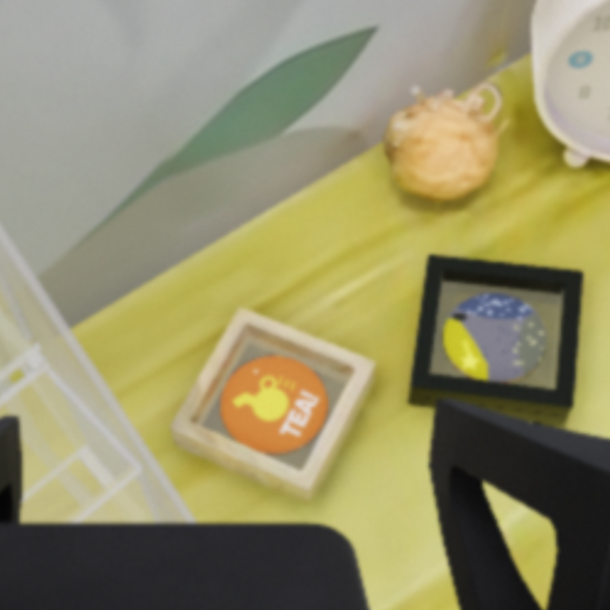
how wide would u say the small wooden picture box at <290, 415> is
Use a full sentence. To grasp the small wooden picture box at <290, 415>, the gripper must open about 69 mm.
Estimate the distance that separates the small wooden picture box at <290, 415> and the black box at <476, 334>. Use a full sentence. A string stretched from the small wooden picture box at <290, 415> to the black box at <476, 334> would measure 90 mm.
